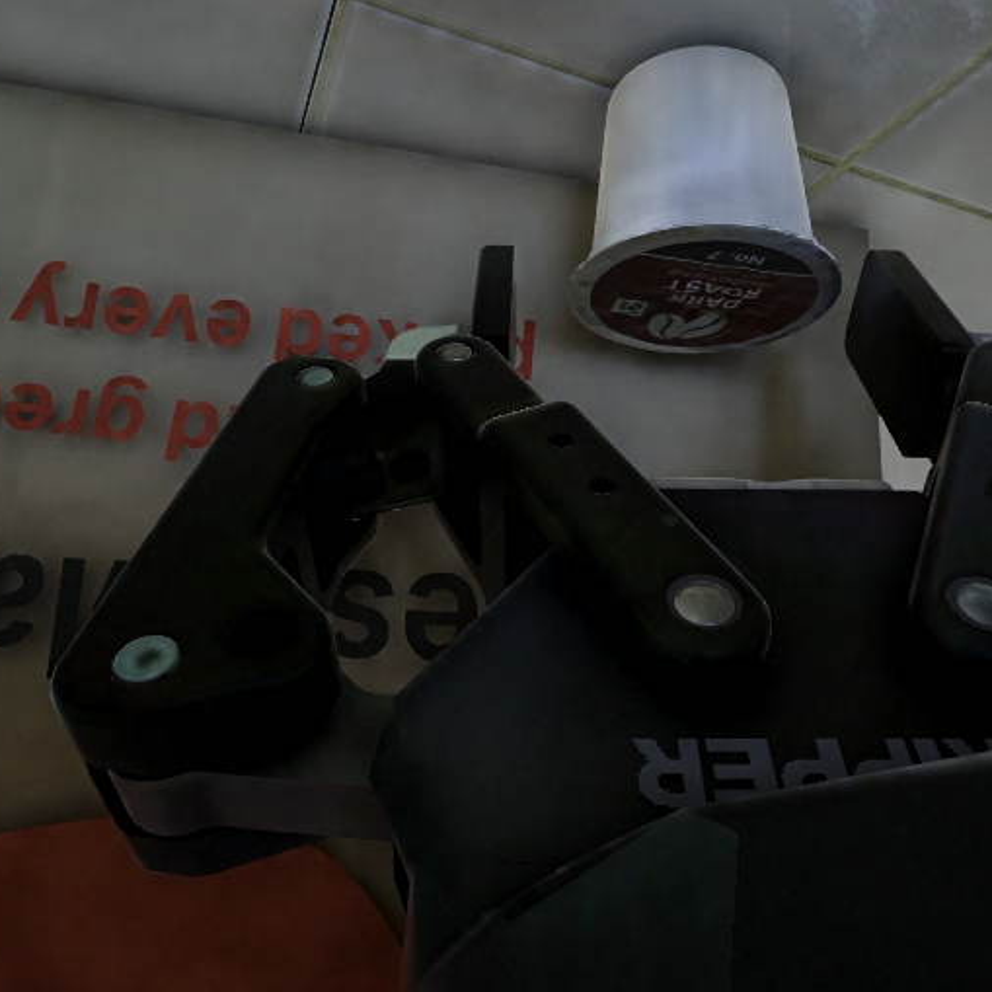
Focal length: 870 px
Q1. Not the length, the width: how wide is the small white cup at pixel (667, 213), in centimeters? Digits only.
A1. 3.9

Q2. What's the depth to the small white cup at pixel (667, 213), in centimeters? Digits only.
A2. 14.6

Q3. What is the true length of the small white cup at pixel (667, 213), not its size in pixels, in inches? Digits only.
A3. 2.3

